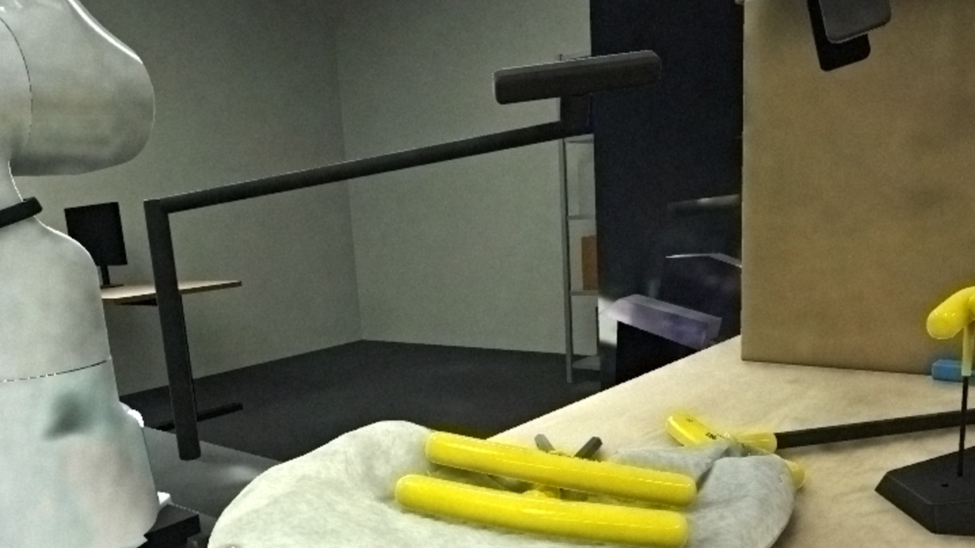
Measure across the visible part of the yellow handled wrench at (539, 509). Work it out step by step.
Physical span: about 12.9 cm
Edge pixels: (396, 489), (687, 530)
Span in pixels = sqrt((687 - 396)^2 + (530 - 489)^2) = 294 px
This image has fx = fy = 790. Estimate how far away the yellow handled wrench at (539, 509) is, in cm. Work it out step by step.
Depth = focal length * physical span / span in pixels = 790 * 12.9 / 294 = 34.7 cm
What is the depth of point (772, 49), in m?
0.692
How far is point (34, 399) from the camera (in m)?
0.538
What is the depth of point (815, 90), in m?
0.676
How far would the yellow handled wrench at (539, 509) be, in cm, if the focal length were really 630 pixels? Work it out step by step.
Depth = focal length * physical span / span in pixels = 630 * 12.9 / 294 = 27.6 cm
